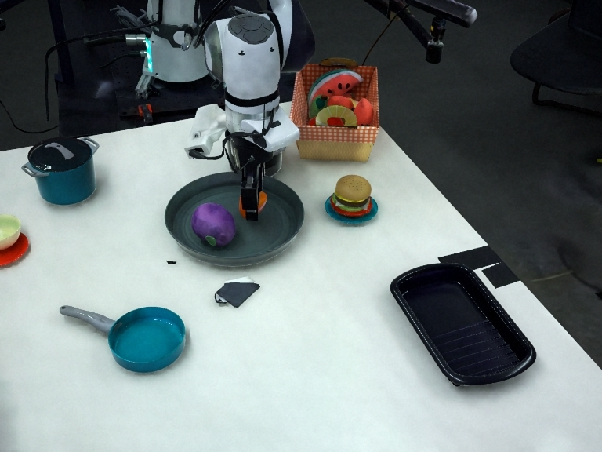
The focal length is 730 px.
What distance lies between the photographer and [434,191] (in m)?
1.426

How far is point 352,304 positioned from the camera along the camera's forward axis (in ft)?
3.862

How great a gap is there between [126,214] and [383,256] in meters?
0.480

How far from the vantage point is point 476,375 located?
1065 millimetres

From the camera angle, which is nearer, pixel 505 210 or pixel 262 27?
pixel 262 27

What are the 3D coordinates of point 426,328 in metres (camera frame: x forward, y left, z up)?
(1.138, -0.197, -0.160)

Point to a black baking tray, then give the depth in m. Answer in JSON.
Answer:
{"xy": [459, 303], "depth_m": 1.182}

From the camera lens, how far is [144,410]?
3.304ft

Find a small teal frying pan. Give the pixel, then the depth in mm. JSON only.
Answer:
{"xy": [139, 337], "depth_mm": 1107}

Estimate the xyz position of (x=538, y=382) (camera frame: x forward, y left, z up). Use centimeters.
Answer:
(106.2, -34.8, -22.9)

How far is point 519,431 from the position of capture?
996 mm

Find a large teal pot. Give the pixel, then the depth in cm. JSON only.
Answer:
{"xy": [81, 186], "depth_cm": 134.3}

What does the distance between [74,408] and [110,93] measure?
0.977m

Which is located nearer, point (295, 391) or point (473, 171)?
point (295, 391)

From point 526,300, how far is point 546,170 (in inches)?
70.37

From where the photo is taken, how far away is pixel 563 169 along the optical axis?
2856 mm

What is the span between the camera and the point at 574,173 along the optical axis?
2836mm

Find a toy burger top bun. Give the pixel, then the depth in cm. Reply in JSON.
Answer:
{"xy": [352, 191], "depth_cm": 131.2}

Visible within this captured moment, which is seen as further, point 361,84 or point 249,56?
point 361,84

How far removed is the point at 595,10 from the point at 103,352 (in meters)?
2.353

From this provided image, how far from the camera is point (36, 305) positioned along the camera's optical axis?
1159mm
